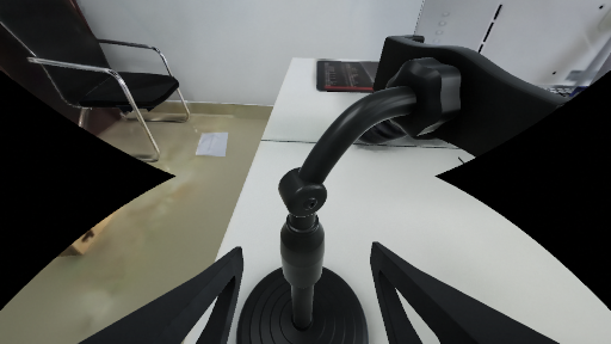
In this picture, how far from the camera is the black cantilever chair at (x=71, y=66), in cm? Answer in JSON.
=> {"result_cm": 120}
Depth estimate for the white paper sheet at (x=210, y=143), please. [cm] Answer in JSON.
=> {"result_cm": 175}
What is the depth value of the black desk stand at (x=426, y=77), in cm? Answer in JSON.
=> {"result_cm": 8}
Along the viewing direction, how far away is pixel (x=355, y=97), in cm? Answer in JSON.
=> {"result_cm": 60}
Looking at this photo, would you say pixel (x=211, y=276) is nearer to the camera than pixel (x=49, y=45)? Answer in JSON.
=> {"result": true}
